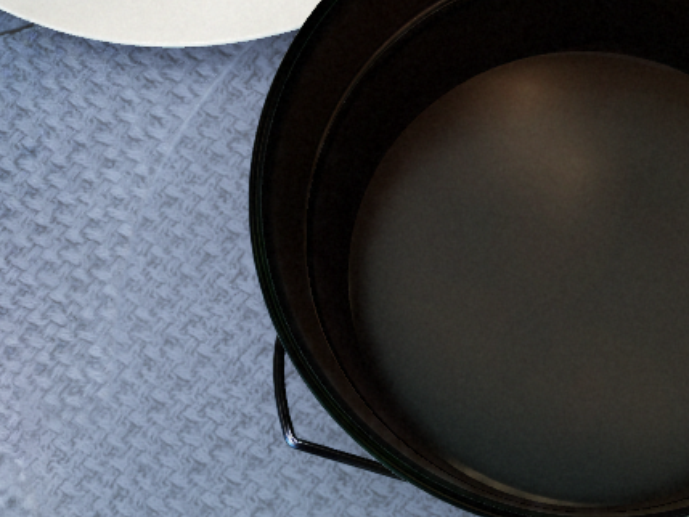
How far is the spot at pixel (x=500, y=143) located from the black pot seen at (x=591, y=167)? 2.7 centimetres
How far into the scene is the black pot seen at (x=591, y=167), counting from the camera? 61.7 centimetres
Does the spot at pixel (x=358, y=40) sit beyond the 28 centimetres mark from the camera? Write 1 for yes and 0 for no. 1
